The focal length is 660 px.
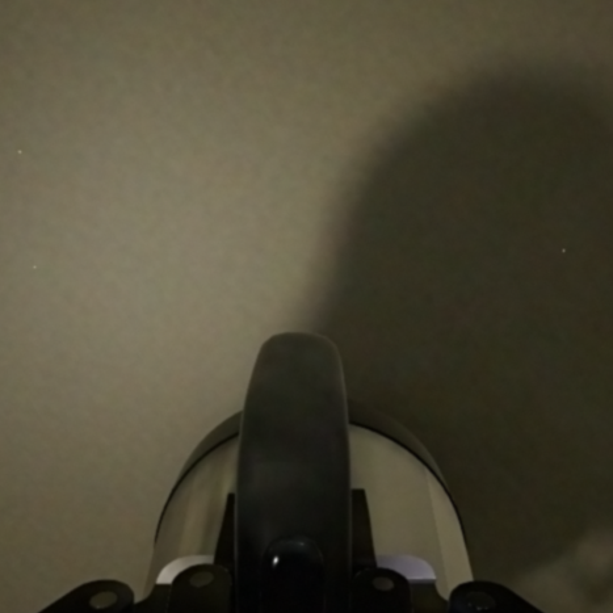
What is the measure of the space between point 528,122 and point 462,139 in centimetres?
3.1

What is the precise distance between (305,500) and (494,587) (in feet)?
0.135

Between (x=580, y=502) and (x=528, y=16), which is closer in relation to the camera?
(x=528, y=16)

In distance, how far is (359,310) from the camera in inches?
13.23

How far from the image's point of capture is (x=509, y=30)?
305 millimetres

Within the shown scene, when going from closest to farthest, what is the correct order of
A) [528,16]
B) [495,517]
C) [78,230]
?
[528,16] < [78,230] < [495,517]

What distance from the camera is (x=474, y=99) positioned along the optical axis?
12.29 inches

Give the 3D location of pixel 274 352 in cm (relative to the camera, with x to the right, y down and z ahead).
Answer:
(-0.8, 1.2, 17.1)

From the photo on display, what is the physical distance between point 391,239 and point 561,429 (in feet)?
0.443

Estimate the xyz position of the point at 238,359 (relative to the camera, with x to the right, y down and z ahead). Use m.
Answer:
(-0.036, 0.027, 0.344)

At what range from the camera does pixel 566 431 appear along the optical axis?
1.130 feet

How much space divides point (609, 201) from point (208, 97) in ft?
0.657

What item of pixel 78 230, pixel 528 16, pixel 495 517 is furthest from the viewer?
pixel 495 517

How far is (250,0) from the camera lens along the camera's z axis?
308mm

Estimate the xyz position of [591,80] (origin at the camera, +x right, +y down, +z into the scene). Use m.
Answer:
(0.133, -0.105, 0.308)

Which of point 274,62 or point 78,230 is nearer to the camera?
point 274,62

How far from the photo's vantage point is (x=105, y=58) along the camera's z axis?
31.6 centimetres

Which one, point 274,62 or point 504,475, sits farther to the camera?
point 504,475

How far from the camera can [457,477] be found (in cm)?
35.3

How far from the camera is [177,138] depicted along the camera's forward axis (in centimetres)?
32.2

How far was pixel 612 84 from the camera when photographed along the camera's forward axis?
1.010 ft

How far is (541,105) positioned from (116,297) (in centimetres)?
22.9

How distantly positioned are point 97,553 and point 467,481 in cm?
21.1
